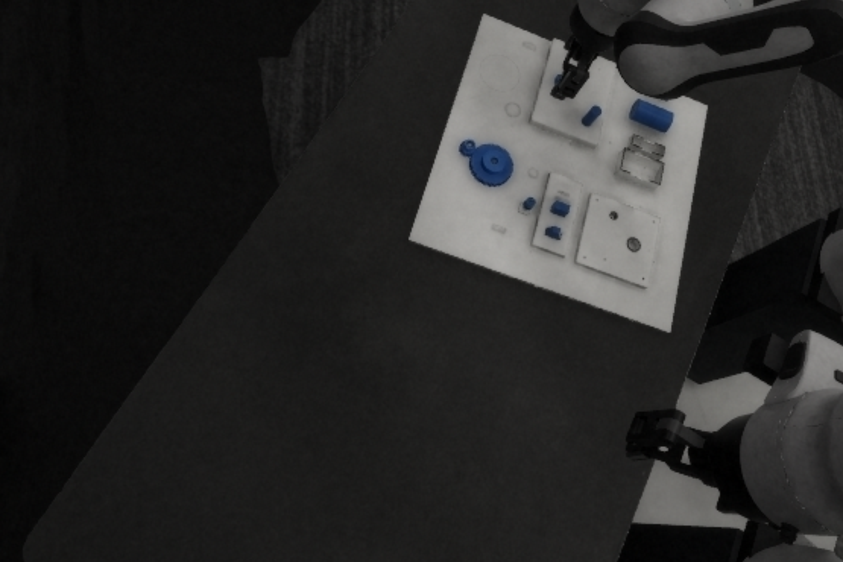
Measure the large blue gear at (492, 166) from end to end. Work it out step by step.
Physical span ≈ 6.2 cm
Edge pixels: (475, 149), (507, 180)
Span in pixels = √((507 - 475)² + (180 - 149)²) = 45 px
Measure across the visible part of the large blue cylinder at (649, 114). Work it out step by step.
Physical span ≈ 6.4 cm
Edge pixels: (631, 107), (671, 123)
Span in pixels = √((671 - 631)² + (123 - 107)²) = 43 px
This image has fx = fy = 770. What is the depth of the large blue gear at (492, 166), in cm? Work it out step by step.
Depth = focal length × physical span / span in pixels = 770 × 6.2 / 45 = 106.1 cm
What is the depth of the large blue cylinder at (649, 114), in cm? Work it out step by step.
Depth = focal length × physical span / span in pixels = 770 × 6.4 / 43 = 114.6 cm
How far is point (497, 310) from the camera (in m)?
1.007
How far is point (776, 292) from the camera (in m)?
1.223
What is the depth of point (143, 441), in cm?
84.0
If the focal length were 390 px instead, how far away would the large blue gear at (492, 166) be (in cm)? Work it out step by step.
Depth = focal length × physical span / span in pixels = 390 × 6.2 / 45 = 53.7 cm
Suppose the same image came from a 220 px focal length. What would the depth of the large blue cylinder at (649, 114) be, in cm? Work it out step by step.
Depth = focal length × physical span / span in pixels = 220 × 6.4 / 43 = 32.7 cm
